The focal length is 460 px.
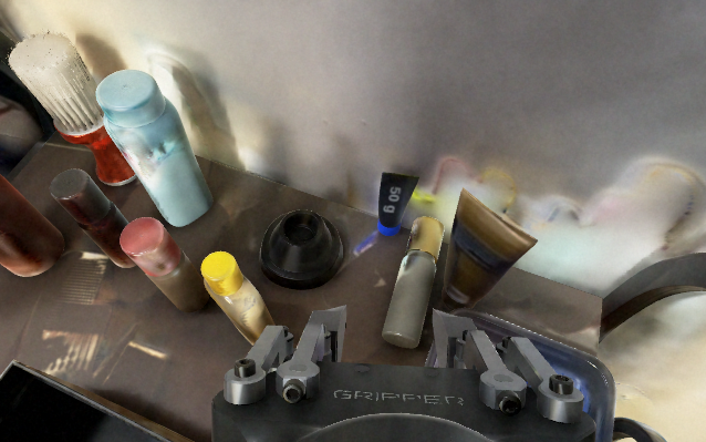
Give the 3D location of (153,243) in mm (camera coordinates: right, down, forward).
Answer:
(-138, 15, 321)

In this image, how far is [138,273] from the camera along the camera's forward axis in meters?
0.439

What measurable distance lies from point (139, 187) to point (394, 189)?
0.274m

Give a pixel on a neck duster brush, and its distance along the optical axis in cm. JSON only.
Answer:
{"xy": [41, 73], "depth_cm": 36.2}

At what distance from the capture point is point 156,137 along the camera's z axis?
0.365m

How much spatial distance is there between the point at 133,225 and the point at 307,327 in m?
0.229

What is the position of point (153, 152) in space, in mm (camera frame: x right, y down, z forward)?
(-160, -55, 372)

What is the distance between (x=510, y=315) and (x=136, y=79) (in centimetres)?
36.6

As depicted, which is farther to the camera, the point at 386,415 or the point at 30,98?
the point at 30,98

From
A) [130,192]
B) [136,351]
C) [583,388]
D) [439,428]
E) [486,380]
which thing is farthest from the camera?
[130,192]

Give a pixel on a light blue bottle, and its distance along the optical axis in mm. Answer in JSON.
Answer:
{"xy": [153, 158], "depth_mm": 378}

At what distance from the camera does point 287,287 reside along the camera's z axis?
0.429 metres

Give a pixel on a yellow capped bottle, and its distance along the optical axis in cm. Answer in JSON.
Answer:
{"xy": [251, 304], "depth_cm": 32.7}

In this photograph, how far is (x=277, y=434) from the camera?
0.102 meters

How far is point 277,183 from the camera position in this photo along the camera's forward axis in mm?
492

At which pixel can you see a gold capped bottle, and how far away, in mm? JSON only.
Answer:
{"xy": [414, 286], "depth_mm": 398}

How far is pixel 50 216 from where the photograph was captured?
1.545 ft

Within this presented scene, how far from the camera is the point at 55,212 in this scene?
0.473m

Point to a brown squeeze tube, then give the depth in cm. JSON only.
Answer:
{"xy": [469, 268], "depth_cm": 35.4}

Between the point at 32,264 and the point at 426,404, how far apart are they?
437 millimetres

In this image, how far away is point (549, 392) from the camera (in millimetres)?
110

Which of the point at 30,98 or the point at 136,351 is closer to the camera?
the point at 136,351
